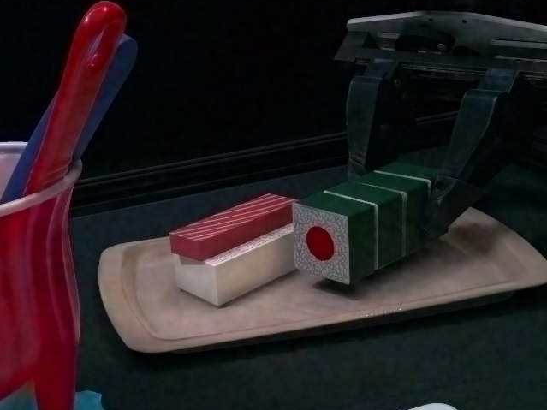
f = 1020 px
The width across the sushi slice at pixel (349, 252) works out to 4.1 cm.
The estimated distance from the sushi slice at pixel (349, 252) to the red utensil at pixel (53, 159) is 19.2 cm.
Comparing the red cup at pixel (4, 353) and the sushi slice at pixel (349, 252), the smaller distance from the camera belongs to the red cup.
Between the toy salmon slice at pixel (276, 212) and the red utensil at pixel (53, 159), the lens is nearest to the red utensil.
